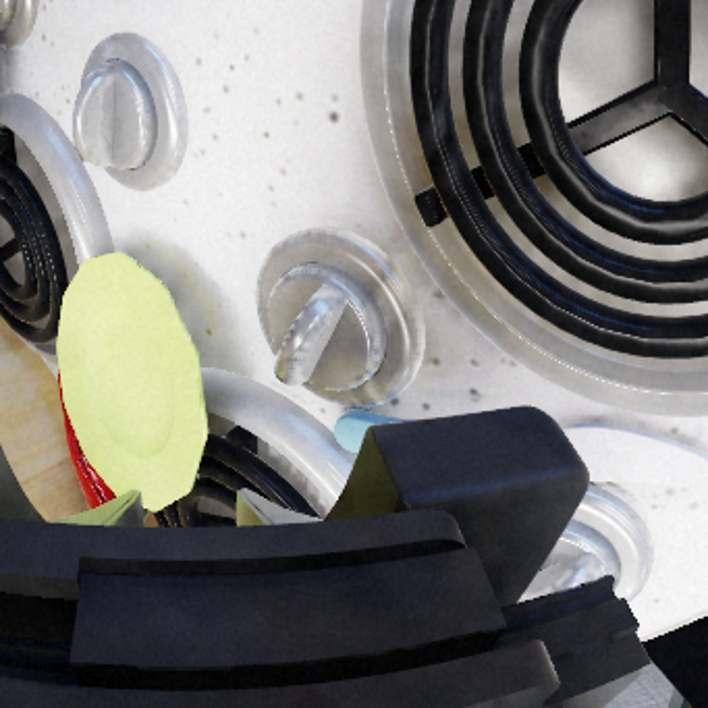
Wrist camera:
Prompt: Is point (46, 154) out past 400 mm from the camera? (yes/no)
Response: no

Prompt: Which is nearest the camera out of point (491, 401) and the green plate located at (142, 428)?
Response: point (491, 401)

Prompt: Identify the one closer to the camera: point (88, 148) or point (291, 36).
Response: point (291, 36)

